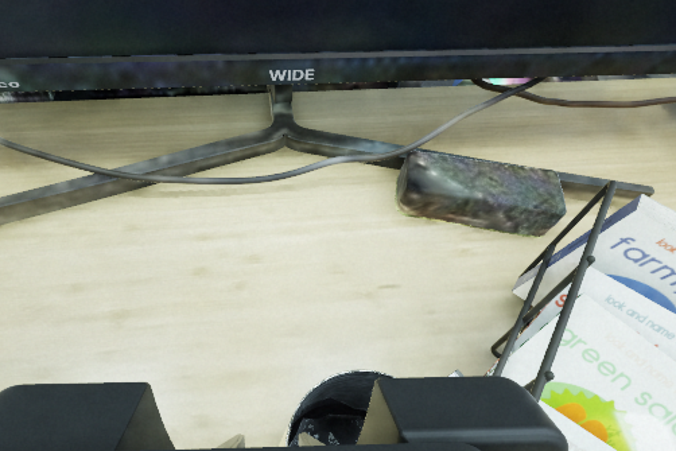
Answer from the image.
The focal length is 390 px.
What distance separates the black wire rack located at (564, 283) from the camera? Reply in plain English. 189 mm from the camera.
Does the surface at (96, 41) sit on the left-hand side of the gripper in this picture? yes
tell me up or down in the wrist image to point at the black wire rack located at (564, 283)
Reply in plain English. Nudge it up.
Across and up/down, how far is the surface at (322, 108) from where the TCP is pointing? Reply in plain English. You'd go 54 mm right and 102 mm up.
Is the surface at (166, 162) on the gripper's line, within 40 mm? no
